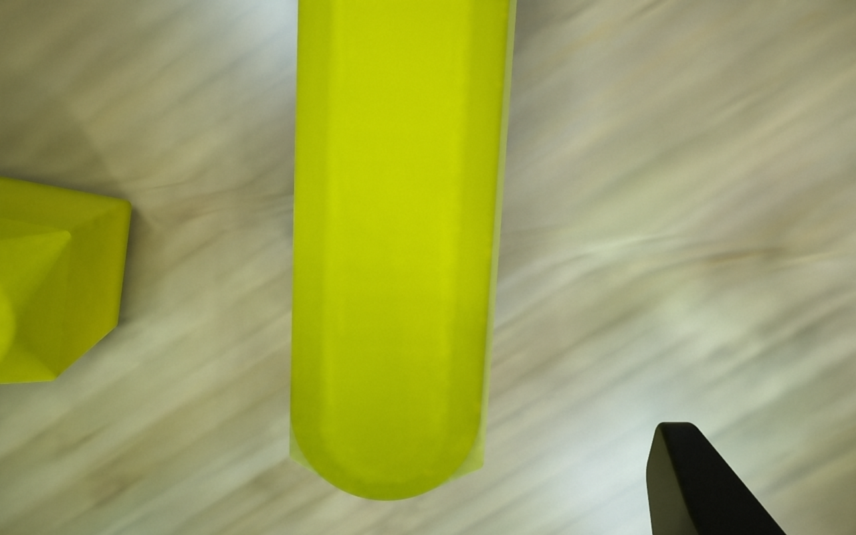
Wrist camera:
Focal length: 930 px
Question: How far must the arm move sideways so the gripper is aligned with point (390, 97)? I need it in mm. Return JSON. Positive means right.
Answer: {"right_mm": 12}

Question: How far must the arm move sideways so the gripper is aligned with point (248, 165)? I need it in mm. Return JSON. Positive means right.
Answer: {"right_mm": -25}

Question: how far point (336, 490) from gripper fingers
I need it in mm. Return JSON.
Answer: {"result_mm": 128}

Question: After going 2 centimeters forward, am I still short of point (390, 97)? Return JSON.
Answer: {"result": true}

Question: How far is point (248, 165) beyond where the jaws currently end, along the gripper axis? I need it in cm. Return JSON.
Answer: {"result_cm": 10.9}

